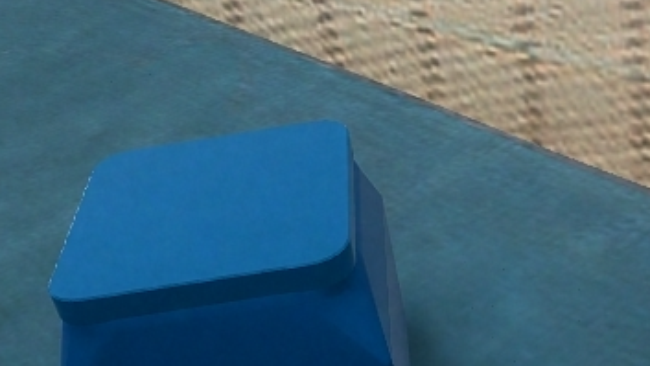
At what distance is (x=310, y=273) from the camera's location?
19.3cm

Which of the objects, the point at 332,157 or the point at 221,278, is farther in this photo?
the point at 332,157

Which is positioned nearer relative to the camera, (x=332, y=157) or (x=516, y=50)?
(x=332, y=157)

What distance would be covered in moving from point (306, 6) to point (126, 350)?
0.432 meters

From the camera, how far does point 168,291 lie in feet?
0.642

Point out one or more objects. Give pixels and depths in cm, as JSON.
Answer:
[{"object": "blue box", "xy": [172, 352], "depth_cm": 20.0}]

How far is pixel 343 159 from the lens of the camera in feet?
0.732

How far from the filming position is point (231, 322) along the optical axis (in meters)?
0.197

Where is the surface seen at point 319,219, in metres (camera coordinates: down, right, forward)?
(0.007, -0.001, 0.204)

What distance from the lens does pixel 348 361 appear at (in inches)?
7.85

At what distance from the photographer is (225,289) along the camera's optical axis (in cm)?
19.5

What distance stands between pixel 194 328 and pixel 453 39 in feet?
1.286

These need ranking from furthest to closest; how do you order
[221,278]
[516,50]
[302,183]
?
1. [516,50]
2. [302,183]
3. [221,278]

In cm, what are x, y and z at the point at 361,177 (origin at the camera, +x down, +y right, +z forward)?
(-0.1, 0.8, 23.2)

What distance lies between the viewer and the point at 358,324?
0.198 metres

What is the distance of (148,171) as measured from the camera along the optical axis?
23.4 centimetres

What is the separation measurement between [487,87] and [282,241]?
15.17 inches

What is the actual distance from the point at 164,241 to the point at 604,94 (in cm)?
36.9
